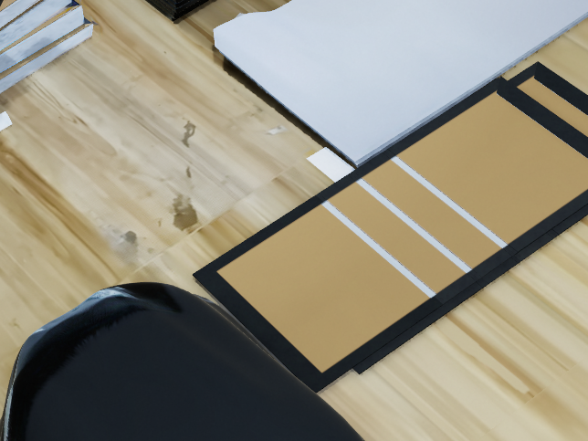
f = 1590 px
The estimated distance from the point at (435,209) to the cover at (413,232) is four centimetres.
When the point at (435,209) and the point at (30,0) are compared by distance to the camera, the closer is the point at (435,209).
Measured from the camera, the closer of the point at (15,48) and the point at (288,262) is the point at (288,262).
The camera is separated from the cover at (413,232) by one hundred eighty centimetres.
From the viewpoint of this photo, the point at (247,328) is one hundred seventy-three centimetres away.
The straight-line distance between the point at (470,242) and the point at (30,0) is seventy-five centimetres.
